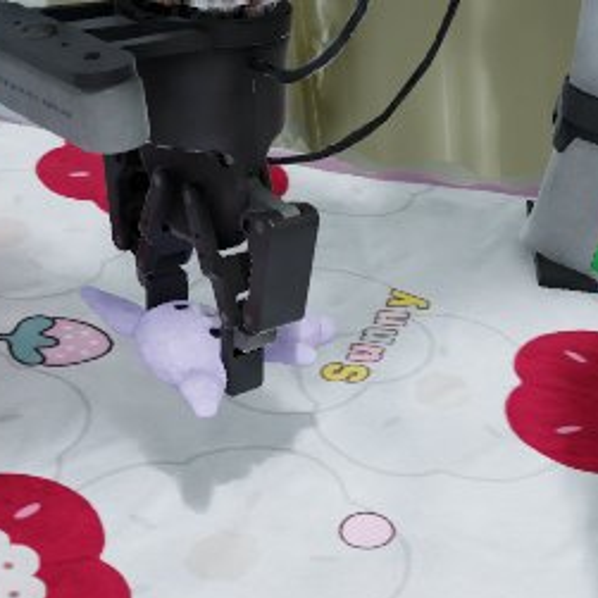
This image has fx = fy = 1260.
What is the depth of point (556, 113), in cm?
101.3
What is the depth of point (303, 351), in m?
0.639
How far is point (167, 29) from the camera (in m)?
0.520
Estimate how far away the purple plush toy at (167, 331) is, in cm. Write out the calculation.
Physical size: about 4.2 cm
Endpoints: (140, 359), (197, 302)
Size in the image = sqrt((197 - 140)^2 + (359 - 302)^2) = 81 px
Depth = focal length * physical size / size in the image = 1260 * 4.2 / 81 = 65.3 cm
